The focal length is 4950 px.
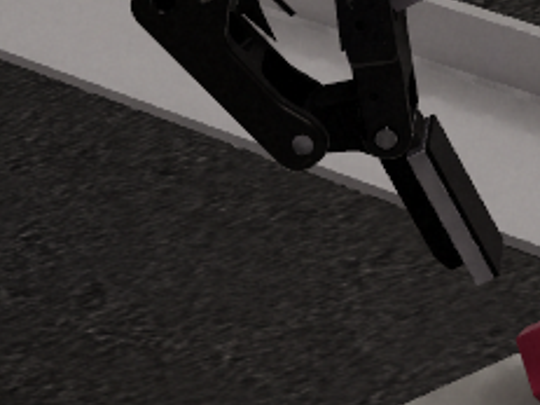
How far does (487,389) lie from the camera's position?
1278 mm

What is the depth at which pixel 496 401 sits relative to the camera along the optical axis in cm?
127.0

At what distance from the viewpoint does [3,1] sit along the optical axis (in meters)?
1.785

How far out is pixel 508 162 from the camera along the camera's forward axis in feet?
5.133

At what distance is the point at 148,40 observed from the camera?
1.722 meters

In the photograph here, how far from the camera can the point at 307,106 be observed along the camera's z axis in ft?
3.835

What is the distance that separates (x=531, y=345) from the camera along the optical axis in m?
1.251

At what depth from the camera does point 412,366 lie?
3117 mm

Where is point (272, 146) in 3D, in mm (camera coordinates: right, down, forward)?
(1, -13, 1161)

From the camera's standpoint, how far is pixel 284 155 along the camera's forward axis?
1.161 meters
